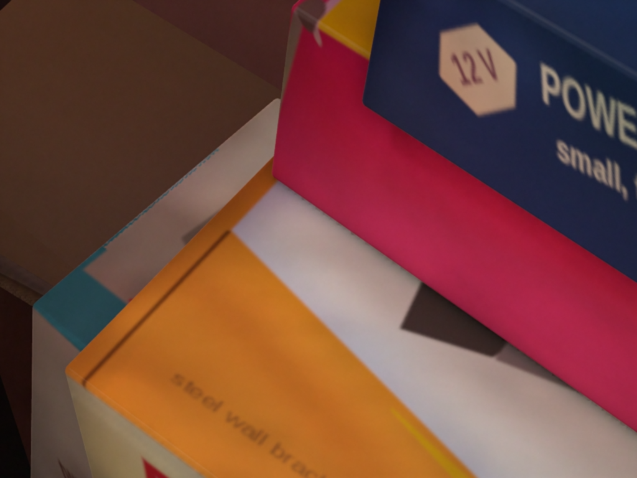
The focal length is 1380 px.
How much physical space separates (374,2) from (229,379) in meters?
0.088

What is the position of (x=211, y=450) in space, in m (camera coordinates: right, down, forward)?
(-0.022, 0.044, 0.286)

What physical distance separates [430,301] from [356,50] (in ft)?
0.193

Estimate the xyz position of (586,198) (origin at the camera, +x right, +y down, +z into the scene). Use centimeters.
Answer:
(5.0, -0.8, 25.8)

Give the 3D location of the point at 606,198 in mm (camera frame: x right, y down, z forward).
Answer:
(53, -8, 255)

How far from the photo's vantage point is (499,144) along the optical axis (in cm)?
26.6

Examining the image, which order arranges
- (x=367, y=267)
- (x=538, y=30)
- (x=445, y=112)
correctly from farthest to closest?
(x=367, y=267), (x=445, y=112), (x=538, y=30)

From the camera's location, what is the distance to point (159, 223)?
1.225 ft

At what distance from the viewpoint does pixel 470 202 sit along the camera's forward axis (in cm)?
29.3

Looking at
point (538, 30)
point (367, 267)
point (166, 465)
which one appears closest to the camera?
point (538, 30)

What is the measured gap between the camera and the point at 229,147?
39.0 cm

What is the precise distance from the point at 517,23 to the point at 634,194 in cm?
3.8

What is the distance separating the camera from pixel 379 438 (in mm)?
289

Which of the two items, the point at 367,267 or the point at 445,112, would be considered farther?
the point at 367,267

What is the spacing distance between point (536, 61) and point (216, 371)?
98 mm

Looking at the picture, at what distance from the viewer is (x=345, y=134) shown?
0.307 metres

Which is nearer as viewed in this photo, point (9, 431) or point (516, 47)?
point (516, 47)

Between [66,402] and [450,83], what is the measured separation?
159 mm

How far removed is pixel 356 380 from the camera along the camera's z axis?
0.974 ft

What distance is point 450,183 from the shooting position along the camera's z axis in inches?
11.58

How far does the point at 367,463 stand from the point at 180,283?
0.061m

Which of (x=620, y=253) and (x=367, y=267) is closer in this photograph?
(x=620, y=253)

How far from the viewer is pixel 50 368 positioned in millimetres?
368
